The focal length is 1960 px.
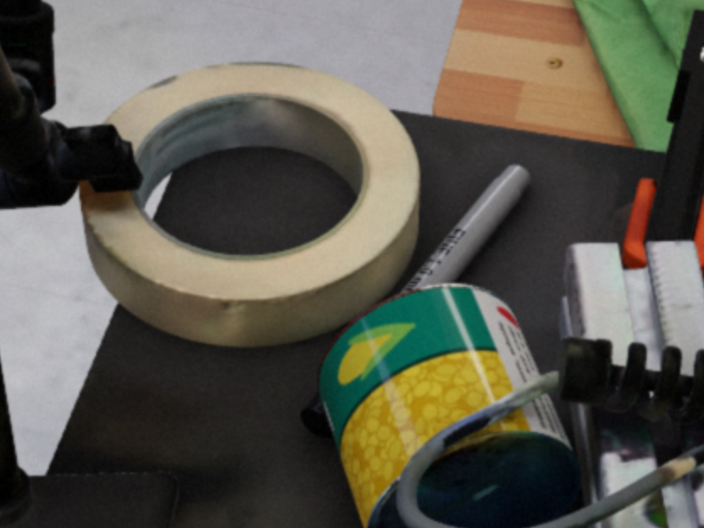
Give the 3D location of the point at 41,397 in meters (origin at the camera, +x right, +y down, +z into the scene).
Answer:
(-0.246, 0.106, 1.559)

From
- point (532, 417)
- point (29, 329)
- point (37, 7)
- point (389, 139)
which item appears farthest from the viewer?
point (29, 329)

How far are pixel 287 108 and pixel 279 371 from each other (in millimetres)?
104

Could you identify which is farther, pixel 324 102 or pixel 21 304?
pixel 21 304

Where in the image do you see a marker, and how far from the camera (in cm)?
[446,253], 65.0 cm

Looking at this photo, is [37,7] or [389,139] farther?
[389,139]

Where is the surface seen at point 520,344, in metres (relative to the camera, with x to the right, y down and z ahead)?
(0.049, 0.024, 0.572)

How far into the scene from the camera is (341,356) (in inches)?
22.47

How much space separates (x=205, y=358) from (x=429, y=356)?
0.108 m

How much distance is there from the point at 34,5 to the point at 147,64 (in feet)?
4.028

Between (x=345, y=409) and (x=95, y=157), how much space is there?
127 millimetres

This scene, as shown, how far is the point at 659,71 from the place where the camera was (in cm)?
94.7

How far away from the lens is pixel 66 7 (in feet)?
6.191

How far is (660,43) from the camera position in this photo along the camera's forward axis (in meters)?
0.964

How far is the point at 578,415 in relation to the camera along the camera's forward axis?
0.585m

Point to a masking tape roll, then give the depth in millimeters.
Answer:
(235, 316), 627 millimeters

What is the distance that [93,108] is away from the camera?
178.9 centimetres

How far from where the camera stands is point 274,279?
62.6 cm

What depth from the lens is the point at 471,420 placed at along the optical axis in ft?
1.734
